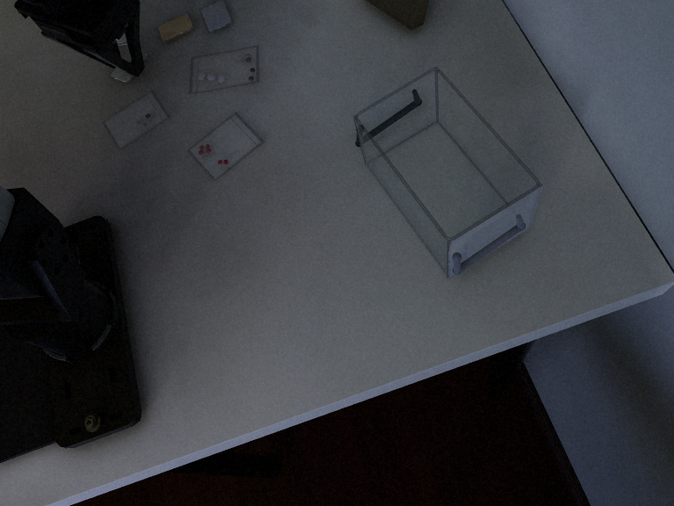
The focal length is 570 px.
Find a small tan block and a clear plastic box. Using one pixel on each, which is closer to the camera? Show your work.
Small tan block: pixel (164, 31), depth ~ 62.1 cm
Clear plastic box: pixel (465, 210), depth ~ 48.2 cm
Comparison: 48.2 < 62.1
Closer to the camera: clear plastic box
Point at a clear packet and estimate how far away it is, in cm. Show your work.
Pixel: (247, 61)
Opposite edges: (189, 76), (258, 63)
Apparent size = sqrt((258 - 189)**2 + (76 - 63)**2) = 70 px
Physical size ~ 7.5 cm
Depth = focal length * physical size / apparent size = 570 * 7.5 / 70 = 61.1 cm
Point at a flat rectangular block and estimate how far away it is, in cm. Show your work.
Pixel: (218, 10)
Opposite edges: (203, 21), (228, 11)
Apparent size = sqrt((228 - 203)**2 + (21 - 11)**2) = 27 px
Physical size ~ 3.0 cm
Depth = focal length * physical size / apparent size = 570 * 3.0 / 27 = 63.3 cm
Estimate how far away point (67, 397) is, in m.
0.468
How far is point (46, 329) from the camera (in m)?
0.428
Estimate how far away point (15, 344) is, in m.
0.504
